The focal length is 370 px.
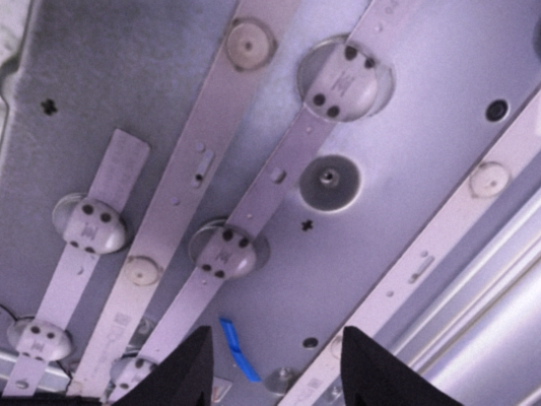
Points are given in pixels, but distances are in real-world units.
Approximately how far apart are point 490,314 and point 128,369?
0.592 ft

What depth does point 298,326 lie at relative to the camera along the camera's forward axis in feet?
0.598

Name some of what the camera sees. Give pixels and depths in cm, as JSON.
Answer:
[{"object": "long blue tape scrap", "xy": [253, 373], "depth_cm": 19.3}, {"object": "white led strip", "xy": [531, 133], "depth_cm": 14.1}]

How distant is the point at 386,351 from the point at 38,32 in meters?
0.139

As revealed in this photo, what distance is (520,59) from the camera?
5.11 inches

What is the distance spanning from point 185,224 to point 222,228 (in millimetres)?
16

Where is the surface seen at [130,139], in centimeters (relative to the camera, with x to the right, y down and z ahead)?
(-5.2, -2.3, 13.4)

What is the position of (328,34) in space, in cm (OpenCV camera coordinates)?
(1.9, -5.7, 12.3)

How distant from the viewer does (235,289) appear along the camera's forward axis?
17.0cm

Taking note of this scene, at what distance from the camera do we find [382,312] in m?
0.179

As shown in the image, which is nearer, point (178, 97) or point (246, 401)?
point (178, 97)

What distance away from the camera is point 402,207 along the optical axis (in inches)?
6.08

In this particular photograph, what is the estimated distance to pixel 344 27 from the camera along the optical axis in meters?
0.123

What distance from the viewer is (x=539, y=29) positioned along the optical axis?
0.131 m

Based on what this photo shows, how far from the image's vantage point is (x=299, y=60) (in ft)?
0.415

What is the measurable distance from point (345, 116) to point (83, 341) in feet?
0.538

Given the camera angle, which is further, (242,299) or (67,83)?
(242,299)

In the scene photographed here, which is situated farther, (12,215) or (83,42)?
(12,215)
